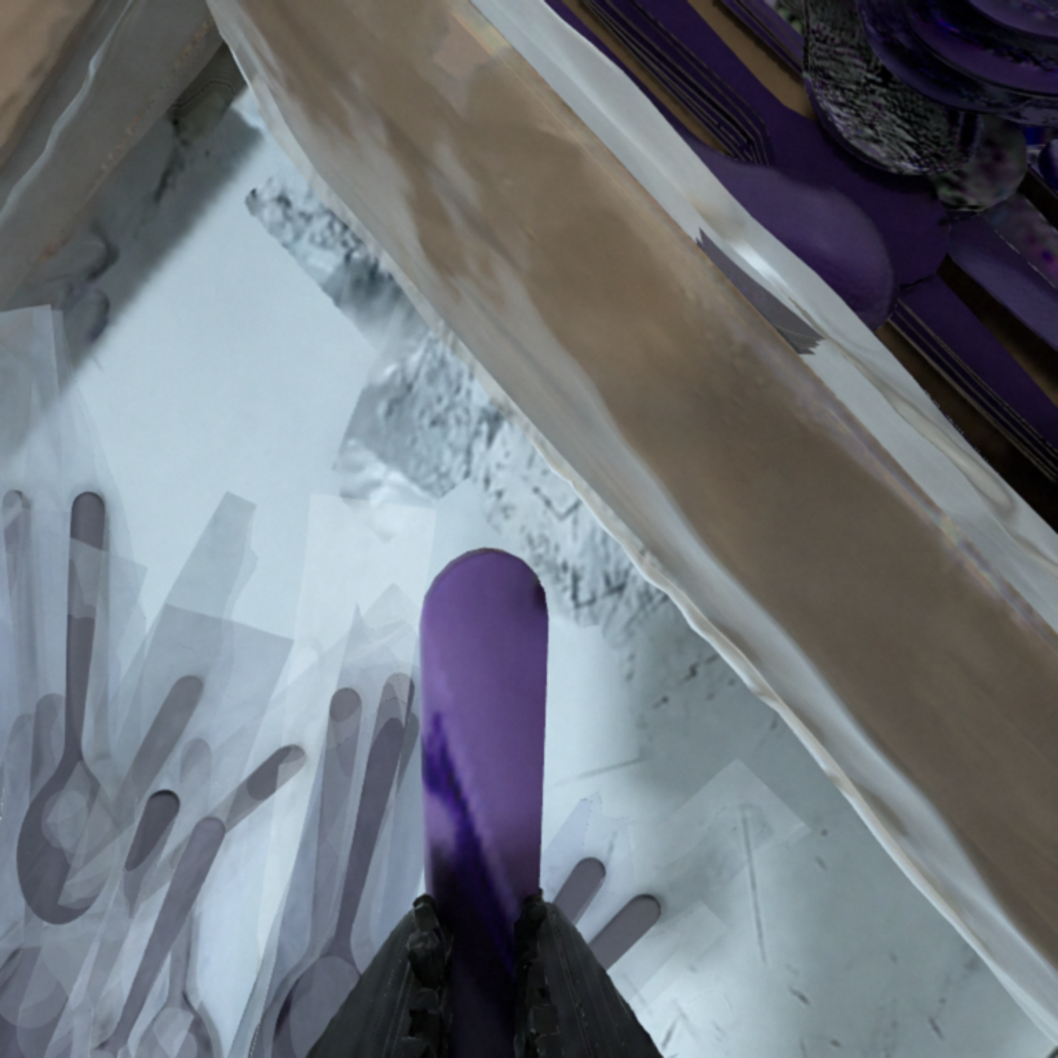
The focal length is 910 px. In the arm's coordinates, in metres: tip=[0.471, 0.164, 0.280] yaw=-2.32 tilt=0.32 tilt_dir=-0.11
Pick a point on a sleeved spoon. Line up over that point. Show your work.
Sleeved spoon: pixel (42, 686)
Going straight down, the gripper lands at: (611, 611)
Offset right in the picture: about -0.199 m
Offset up in the picture: about -0.030 m
Picture right, in the arm's axes = (cos(yaw), sin(yaw)) = (cos(-2.32), sin(-2.32)) = (-0.681, -0.732)
Picture up, in the arm's axes = (-sin(yaw), cos(yaw)) = (0.732, -0.681)
Move = offset right * picture right + offset up * picture up = -0.199 * (-0.681, -0.732) + (-0.030) * (0.732, -0.681) = (0.114, 0.166) m
New position = tip + move = (0.471, 0.164) + (0.114, 0.166) = (0.585, 0.330) m
Length of the move = sqrt(0.114^2 + 0.166^2) = 0.201 m
Lined up to begin with (within 0.02 m)? 0.201 >= 0.02, so no
